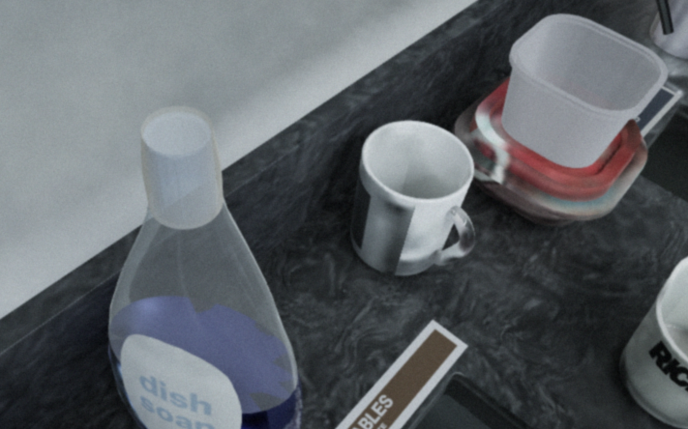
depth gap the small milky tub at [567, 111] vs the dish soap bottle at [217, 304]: 0.219 m
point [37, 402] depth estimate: 0.385 m
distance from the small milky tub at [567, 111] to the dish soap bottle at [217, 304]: 0.332 m
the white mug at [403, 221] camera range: 0.457 m
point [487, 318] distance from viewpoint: 0.500 m
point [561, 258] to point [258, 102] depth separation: 0.126 m
